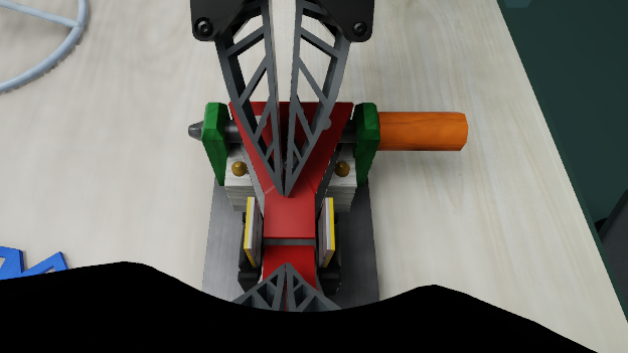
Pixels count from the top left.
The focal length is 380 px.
### Depth-wise, which is further back, the bar at pixel x=413, y=124 or the spot at pixel x=238, y=77?
The bar at pixel x=413, y=124 is further away.

### Looking at this photo, is the spot at pixel x=61, y=142 farther from the camera than the spot at pixel x=182, y=14? Answer yes or no.
No.

### What's the distance from my viewpoint to the spot at pixel x=409, y=109?
Close to 9.8 in.

### Find the depth of the spot at pixel x=472, y=133.
Its depth is about 9.5 in.

### Say the depth of the spot at pixel x=24, y=164.
8.6 in.

### I'd like the distance from the camera to the spot at pixel x=15, y=75.
9.7 in.

### distance the spot at pixel x=15, y=75 and the bar at pixel x=413, y=124
Best guess: 10.3 in.

